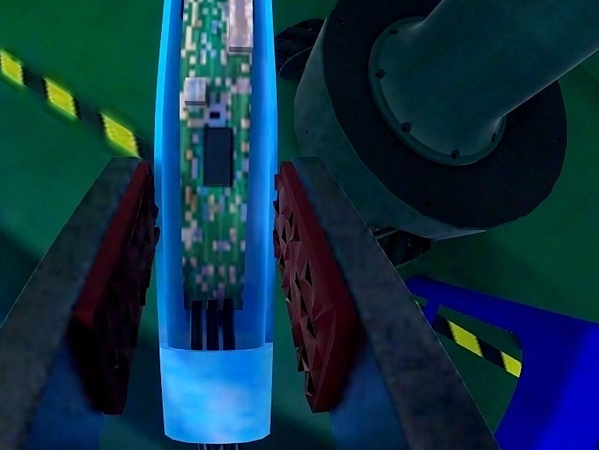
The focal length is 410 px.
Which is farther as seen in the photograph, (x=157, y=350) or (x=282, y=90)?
(x=282, y=90)

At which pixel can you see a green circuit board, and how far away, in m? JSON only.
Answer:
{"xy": [226, 81], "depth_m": 0.078}

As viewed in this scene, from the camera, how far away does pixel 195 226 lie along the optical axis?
77mm

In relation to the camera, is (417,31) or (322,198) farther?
(417,31)

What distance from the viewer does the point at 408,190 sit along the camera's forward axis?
560 mm

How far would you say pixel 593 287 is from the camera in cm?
96.0

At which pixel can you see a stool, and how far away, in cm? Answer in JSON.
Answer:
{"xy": [593, 378], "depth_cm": 39.8}

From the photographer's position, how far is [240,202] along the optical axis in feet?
0.257

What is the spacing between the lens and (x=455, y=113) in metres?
0.501

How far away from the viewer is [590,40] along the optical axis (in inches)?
11.83

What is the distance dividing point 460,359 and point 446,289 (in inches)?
9.83

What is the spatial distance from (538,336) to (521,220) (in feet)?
1.767

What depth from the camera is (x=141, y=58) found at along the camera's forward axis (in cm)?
78.0

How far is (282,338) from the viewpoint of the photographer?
2.540 ft

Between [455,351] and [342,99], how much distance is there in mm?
609

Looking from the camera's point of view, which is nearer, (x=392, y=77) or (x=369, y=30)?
(x=392, y=77)

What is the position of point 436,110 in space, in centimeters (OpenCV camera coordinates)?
(18.6, -14.7, 51.6)

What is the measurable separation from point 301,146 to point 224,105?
26.55 inches

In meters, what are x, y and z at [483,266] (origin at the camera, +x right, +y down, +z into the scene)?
(0.424, 0.099, 0.884)
